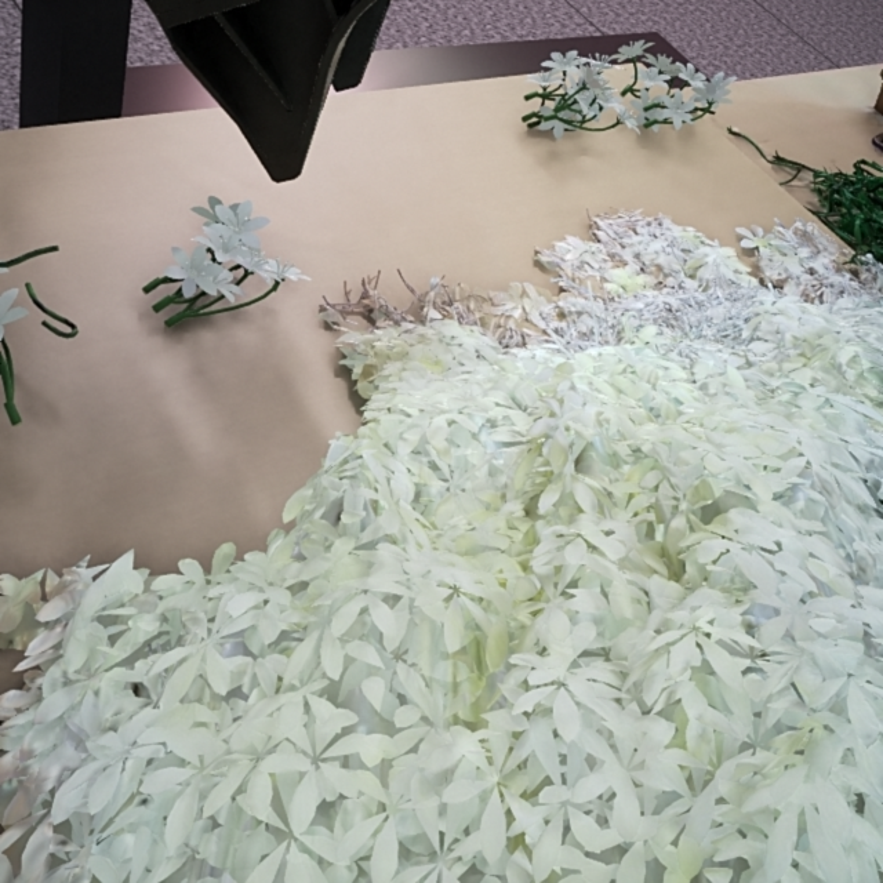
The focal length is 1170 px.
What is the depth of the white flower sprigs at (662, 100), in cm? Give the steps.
Real size ≈ 4.6 cm
Opposite edges: (651, 128), (678, 63)
Size in the image = sqrt((678 - 651)^2 + (128 - 63)^2) = 70 px
Depth = focal length * real size / size in the image = 1170 * 4.6 / 70 = 76.9 cm
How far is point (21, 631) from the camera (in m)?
0.39
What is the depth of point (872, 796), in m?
0.29
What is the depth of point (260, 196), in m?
0.59
